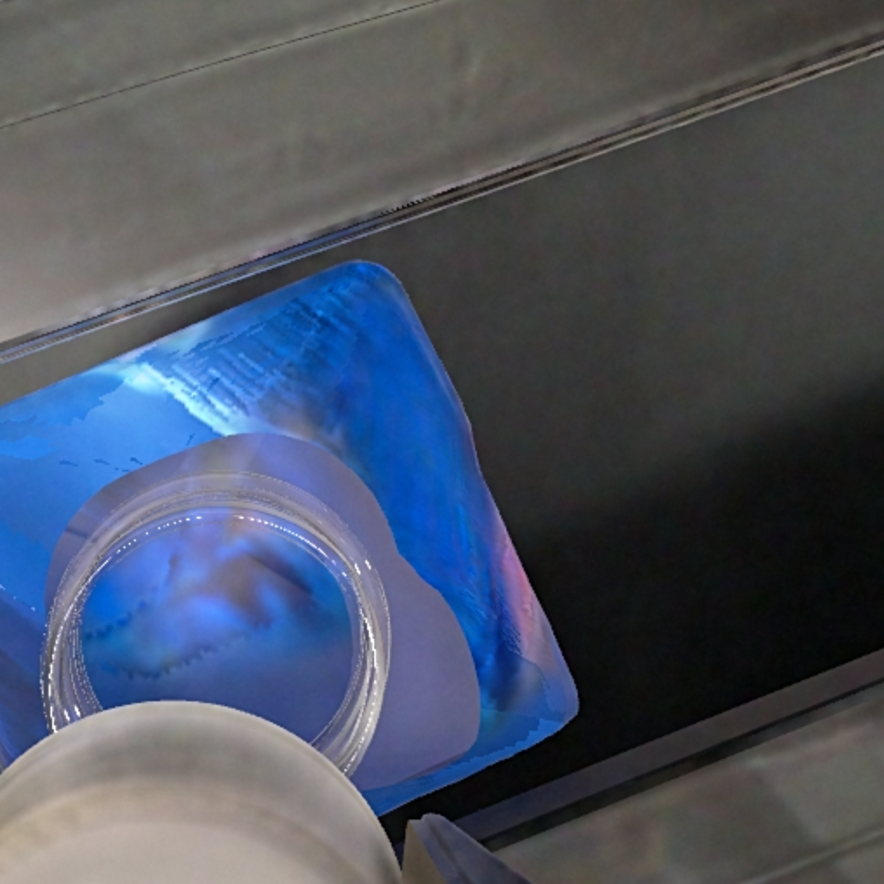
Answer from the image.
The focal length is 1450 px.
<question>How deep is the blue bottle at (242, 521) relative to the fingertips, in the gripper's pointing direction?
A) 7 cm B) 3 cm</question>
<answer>B)</answer>
